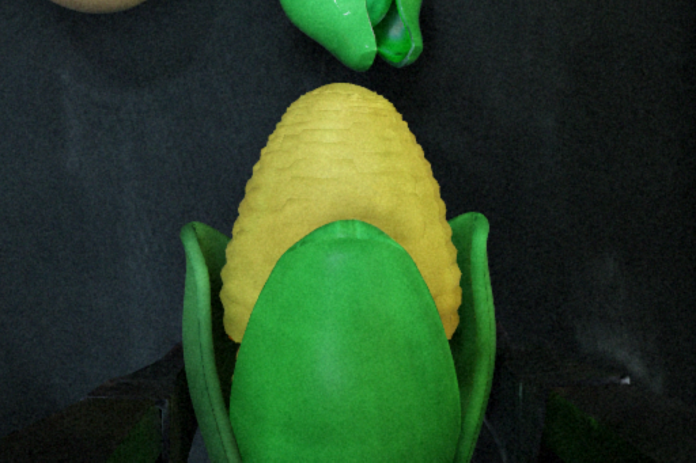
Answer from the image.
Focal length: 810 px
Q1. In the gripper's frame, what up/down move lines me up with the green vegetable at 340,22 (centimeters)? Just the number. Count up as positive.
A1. 4.9

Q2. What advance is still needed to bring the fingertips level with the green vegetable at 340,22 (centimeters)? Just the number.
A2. 5.2

